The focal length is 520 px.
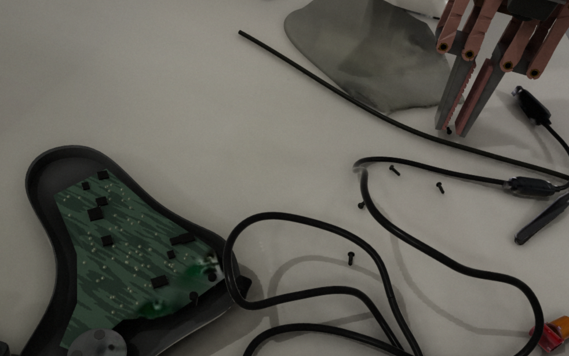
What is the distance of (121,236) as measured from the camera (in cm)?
23.6

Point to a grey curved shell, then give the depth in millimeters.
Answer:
[343, 44], 501 millimeters

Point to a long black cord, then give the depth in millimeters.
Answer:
(325,84), 437 millimeters

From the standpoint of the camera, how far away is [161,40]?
445mm

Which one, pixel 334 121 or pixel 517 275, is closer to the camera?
pixel 517 275

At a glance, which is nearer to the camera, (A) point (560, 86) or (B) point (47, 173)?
(B) point (47, 173)

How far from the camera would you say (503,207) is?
0.362 m

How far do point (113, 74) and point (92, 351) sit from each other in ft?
0.802

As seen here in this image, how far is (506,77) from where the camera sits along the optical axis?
53.0 centimetres

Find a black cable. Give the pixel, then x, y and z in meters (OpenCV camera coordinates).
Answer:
[520,185], at (0.165, 0.005, 0.368)

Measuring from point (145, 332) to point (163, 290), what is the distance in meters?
0.019

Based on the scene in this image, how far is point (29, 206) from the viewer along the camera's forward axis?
27.7cm

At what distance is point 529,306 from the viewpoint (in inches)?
11.63

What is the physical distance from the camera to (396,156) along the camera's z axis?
15.06 inches

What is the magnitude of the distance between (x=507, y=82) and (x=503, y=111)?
0.066 metres

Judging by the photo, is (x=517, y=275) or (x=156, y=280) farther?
(x=517, y=275)

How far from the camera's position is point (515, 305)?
294 mm

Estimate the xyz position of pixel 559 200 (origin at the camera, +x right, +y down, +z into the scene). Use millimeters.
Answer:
(193, 16, 367)

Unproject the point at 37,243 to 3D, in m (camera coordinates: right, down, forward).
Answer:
(-0.124, 0.033, 0.260)

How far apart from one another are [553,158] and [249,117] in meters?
0.250
